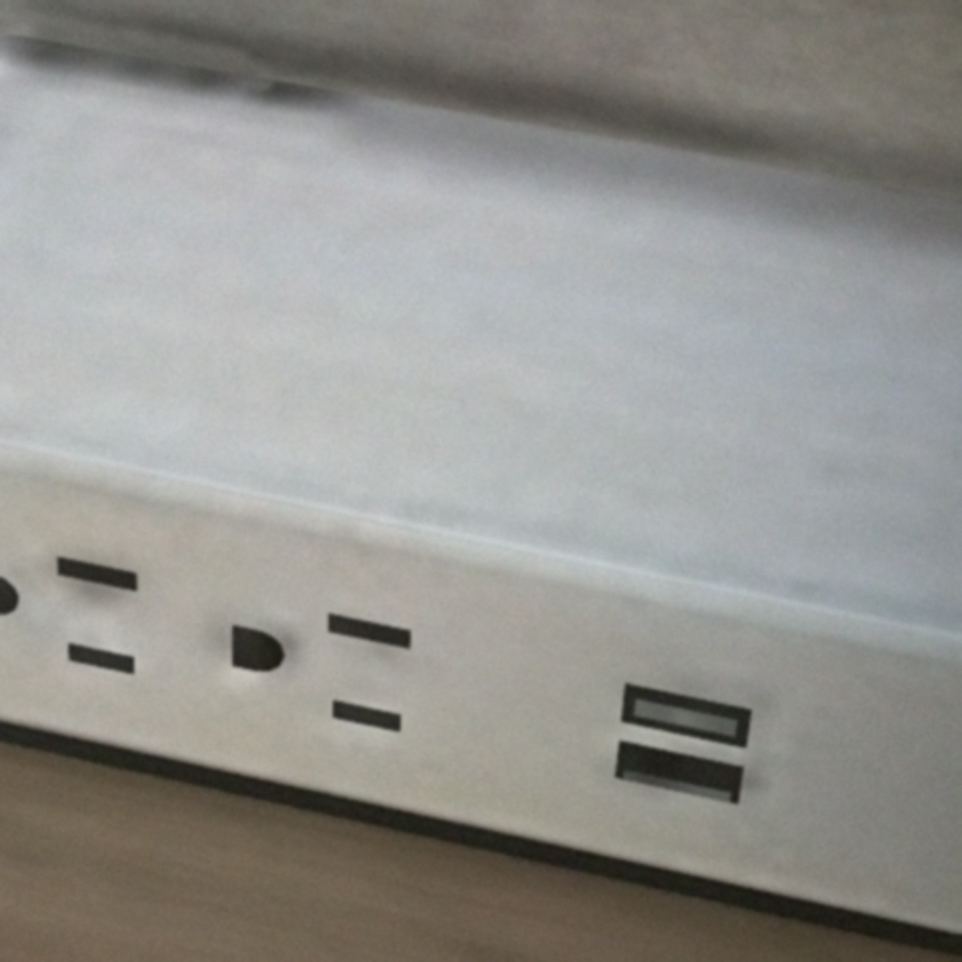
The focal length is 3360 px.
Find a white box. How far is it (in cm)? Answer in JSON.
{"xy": [361, 524], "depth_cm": 34.0}
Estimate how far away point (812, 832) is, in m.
0.349
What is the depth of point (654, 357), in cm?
35.6
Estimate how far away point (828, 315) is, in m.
0.361
